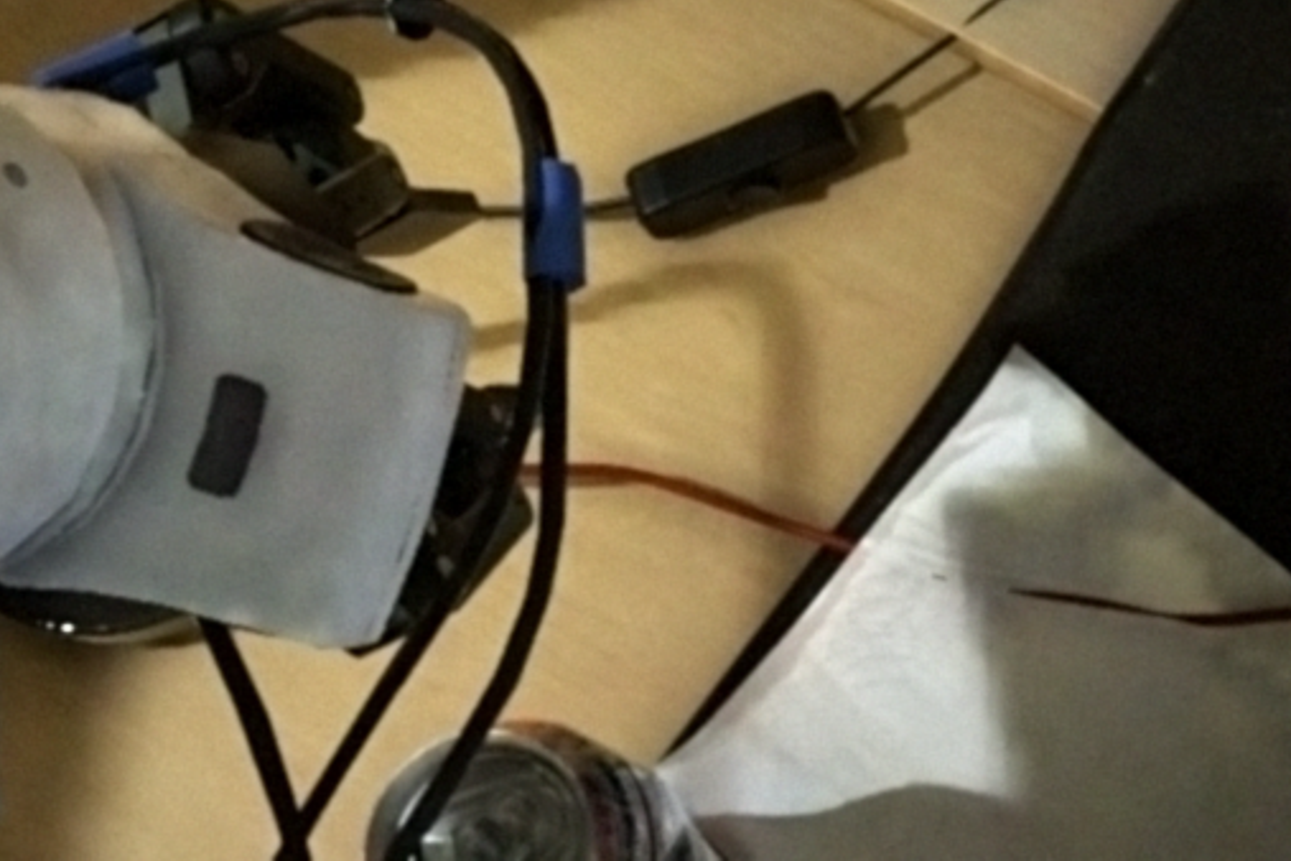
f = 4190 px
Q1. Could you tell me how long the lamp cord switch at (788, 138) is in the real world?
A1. 0.059 m

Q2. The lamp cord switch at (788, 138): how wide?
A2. 0.022 m

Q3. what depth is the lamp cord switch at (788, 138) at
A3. 1.055 m

